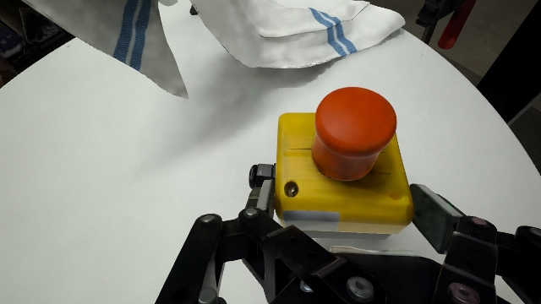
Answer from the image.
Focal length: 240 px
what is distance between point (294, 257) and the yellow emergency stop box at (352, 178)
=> The straight-line distance between point (294, 257) and the yellow emergency stop box at (352, 178) is 66 mm.
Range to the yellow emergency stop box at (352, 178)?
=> Looking through the camera, the yellow emergency stop box at (352, 178) is about 130 mm away.
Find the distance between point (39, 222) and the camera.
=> Seen from the camera, point (39, 222) lies at a depth of 314 mm.
